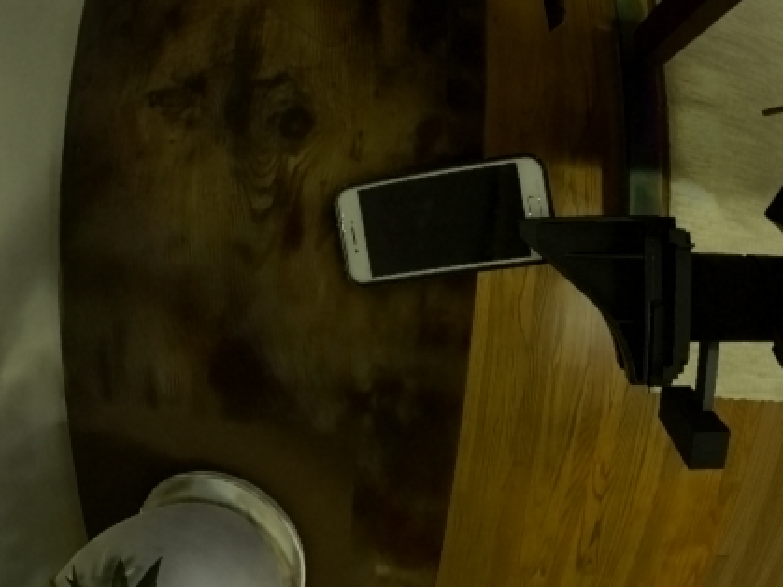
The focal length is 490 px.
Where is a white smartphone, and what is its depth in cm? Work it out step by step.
Location: (412, 206)
Opposite edges: (438, 166), (453, 274)
Span in the image = √((453 - 438)² + (274 - 166)²) = 109 px
Real span ≈ 7.0 cm
Distance = focal length × real span / span in the image = 490 × 7.0 / 109 = 31.5 cm
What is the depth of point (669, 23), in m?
0.59
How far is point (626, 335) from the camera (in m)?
0.27
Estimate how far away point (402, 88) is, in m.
0.30
